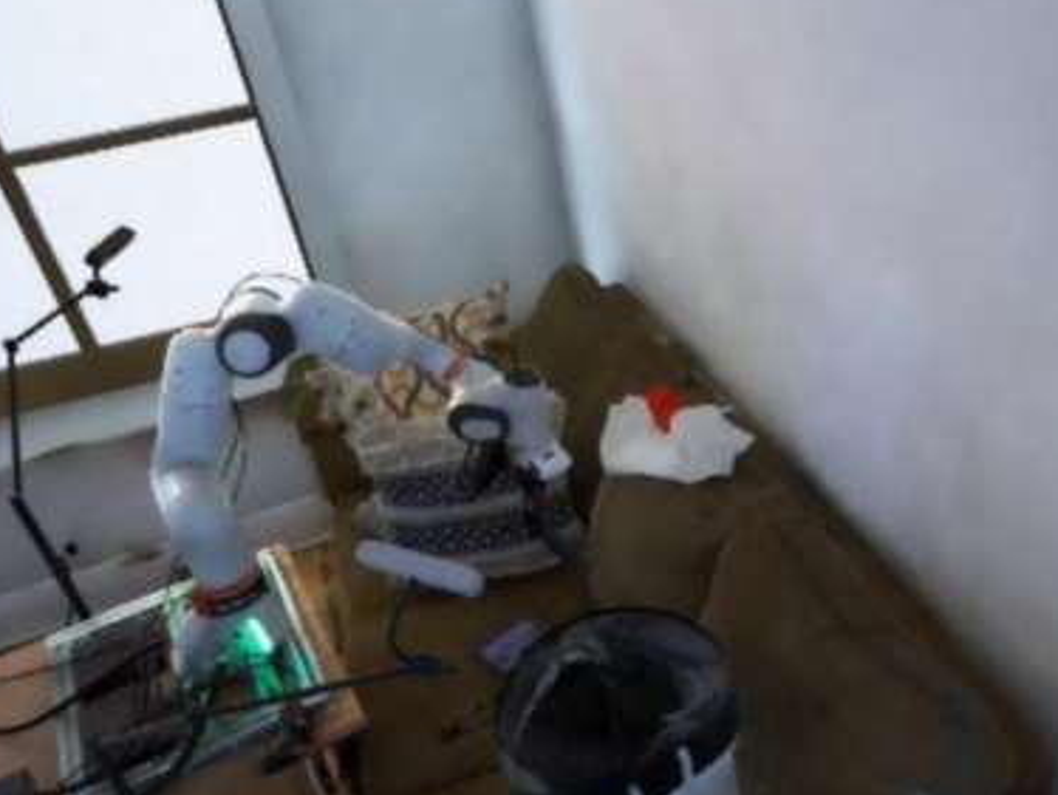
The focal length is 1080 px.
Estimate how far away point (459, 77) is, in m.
2.985
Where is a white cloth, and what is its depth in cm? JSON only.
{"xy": [700, 454], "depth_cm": 217.4}
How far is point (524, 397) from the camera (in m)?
1.858
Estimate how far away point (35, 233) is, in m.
3.021
